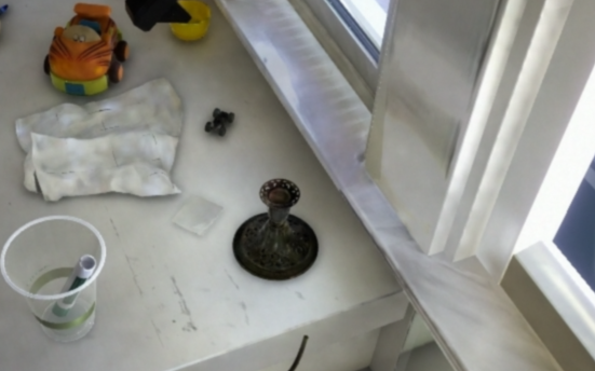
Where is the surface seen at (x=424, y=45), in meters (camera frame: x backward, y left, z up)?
(-0.727, -0.109, 0.120)

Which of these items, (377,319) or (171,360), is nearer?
(171,360)

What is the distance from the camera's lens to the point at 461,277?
820 millimetres

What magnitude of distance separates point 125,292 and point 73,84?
12.32 inches

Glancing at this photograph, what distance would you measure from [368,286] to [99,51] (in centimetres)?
44.7

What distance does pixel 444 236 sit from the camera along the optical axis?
821mm

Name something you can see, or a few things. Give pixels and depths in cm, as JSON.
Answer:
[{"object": "dark metal candle holder", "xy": [281, 202], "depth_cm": 87.9}, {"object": "translucent flat square", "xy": [203, 211], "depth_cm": 94.2}, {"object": "orange toy car", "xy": [82, 57], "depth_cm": 102.9}, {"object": "clear plastic cup", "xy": [69, 315], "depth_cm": 77.5}, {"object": "white crumpled paper towel", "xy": [132, 175], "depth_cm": 95.1}]

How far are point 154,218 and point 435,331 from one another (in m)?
0.340

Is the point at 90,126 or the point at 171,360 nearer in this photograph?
the point at 171,360

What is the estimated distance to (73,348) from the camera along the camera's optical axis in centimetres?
81.5

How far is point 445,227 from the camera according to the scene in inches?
31.81

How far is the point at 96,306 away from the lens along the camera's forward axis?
0.849 metres

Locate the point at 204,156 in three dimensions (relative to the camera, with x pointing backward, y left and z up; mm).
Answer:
(-1002, 112, 34)

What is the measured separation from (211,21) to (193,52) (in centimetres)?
7.3

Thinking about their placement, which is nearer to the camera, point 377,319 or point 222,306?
point 222,306

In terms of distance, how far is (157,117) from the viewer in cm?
103.5

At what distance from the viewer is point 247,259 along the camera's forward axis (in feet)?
2.941

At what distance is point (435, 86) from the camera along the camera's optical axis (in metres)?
0.730
